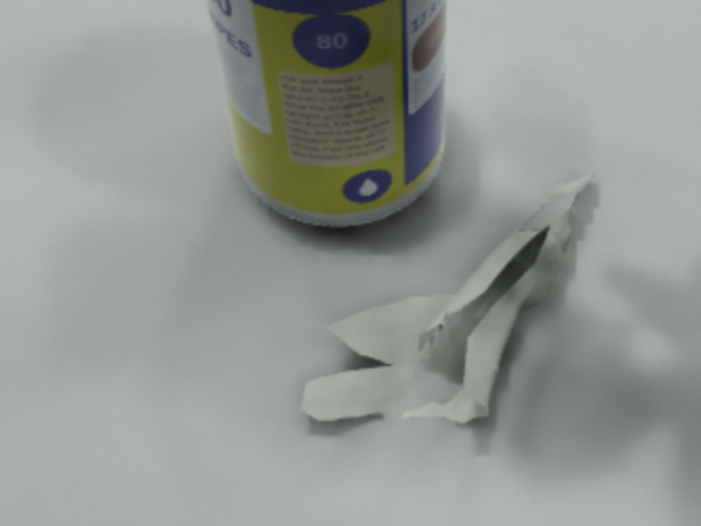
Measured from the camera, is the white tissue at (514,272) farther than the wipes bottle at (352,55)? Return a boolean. True
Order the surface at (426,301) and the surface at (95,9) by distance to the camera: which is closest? surface at (426,301)
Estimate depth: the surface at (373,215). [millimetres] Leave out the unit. 622
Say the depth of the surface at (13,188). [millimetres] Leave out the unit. 653
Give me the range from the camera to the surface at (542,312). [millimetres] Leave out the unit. 595
